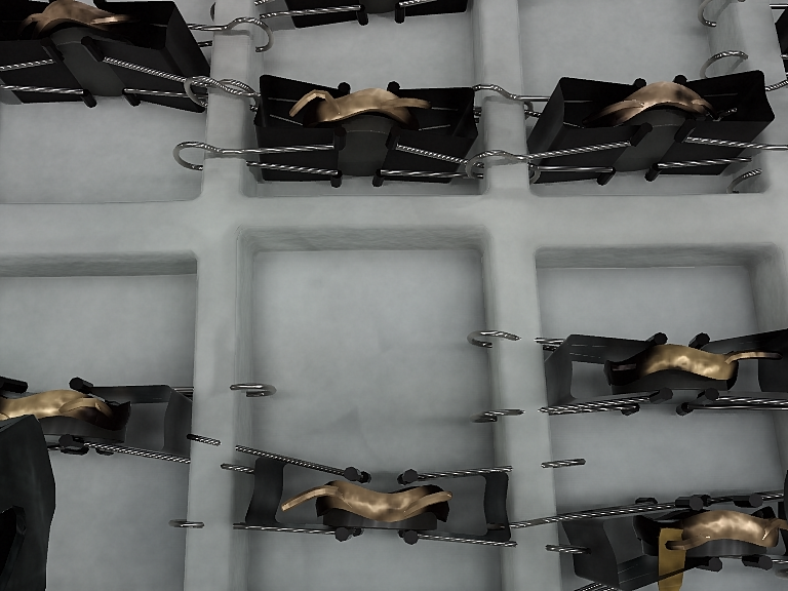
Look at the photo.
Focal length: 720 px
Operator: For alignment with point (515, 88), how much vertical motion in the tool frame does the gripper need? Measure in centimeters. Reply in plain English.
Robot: Nudge it 1.9 centimeters up.
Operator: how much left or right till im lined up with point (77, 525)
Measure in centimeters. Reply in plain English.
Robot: 11.4 centimeters to the left, approximately.
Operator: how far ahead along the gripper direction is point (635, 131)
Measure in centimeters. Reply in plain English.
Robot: Point (635, 131): 18.0 centimeters.
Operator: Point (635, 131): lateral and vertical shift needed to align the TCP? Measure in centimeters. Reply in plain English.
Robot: Correction is 8.3 centimeters to the right and 0.7 centimeters up.
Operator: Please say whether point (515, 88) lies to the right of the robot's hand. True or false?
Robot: true
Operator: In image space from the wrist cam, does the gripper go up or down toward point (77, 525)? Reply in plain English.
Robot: Down in the wrist-cam view.
